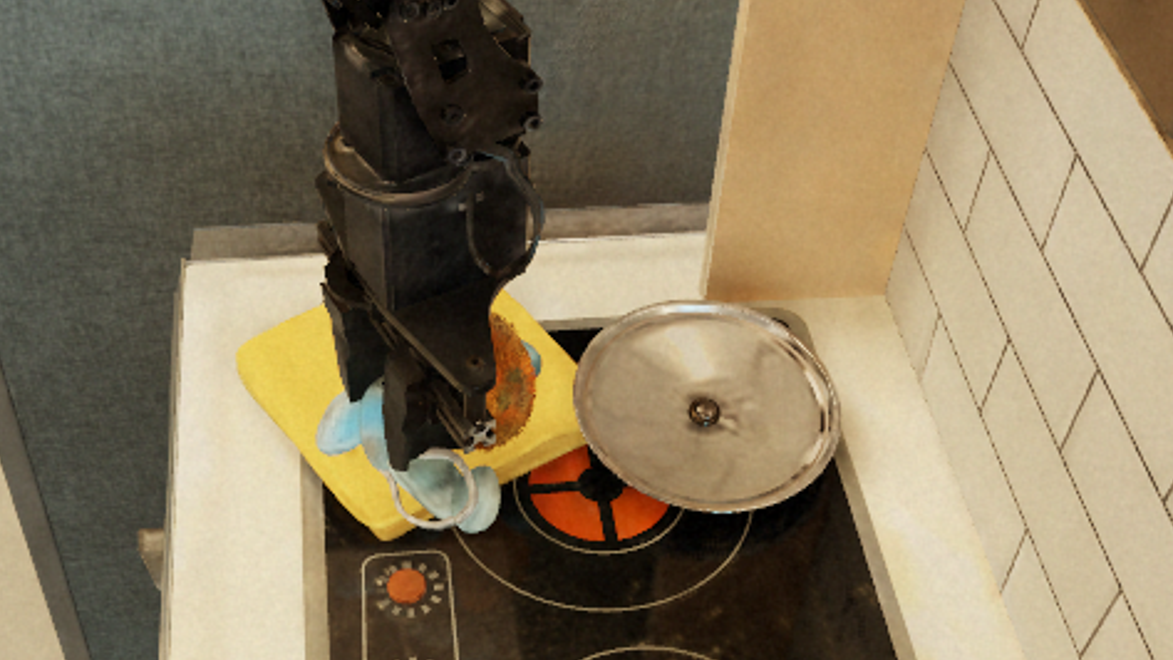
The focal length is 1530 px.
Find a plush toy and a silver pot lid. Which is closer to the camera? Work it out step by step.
Plush toy: pixel (435, 492), depth ≈ 47.9 cm
Silver pot lid: pixel (703, 442), depth ≈ 54.3 cm
Compare the depths: 47.9 < 54.3
Answer: plush toy
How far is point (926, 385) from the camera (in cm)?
57.6
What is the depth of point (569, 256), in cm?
62.3
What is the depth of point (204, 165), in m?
0.757
